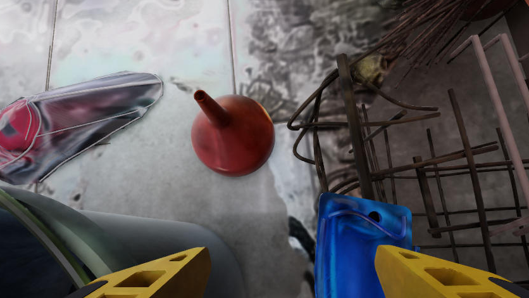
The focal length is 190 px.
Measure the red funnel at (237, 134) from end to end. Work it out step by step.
True size ≈ 14.4 cm
Edge pixels: (191, 131), (275, 137)
Size in the image = √((275 − 191)² + (137 − 131)²) = 84 px
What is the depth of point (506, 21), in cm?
38.9
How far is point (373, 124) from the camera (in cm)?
18.7
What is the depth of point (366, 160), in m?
0.140
